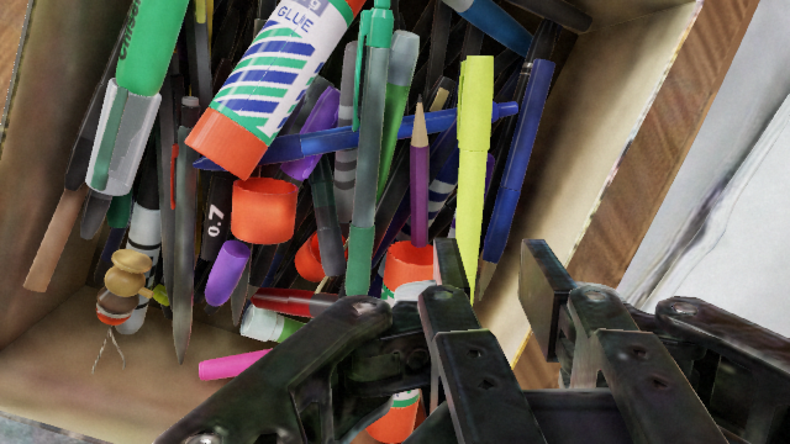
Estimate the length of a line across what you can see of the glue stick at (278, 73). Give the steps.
Real size ≈ 2.5 cm
Endpoints: (245, 52), (304, 91)
Size in the image = √((304 − 245)² + (91 − 52)²) = 71 px
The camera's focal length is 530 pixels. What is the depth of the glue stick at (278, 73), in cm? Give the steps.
Depth = focal length × real size ÷ size in the image = 530 × 2.5 ÷ 71 = 18.7 cm
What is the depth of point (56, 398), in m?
0.215
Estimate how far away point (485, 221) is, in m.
0.243
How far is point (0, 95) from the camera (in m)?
0.266
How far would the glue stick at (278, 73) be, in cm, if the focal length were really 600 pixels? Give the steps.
Depth = focal length × real size ÷ size in the image = 600 × 2.5 ÷ 71 = 21.1 cm
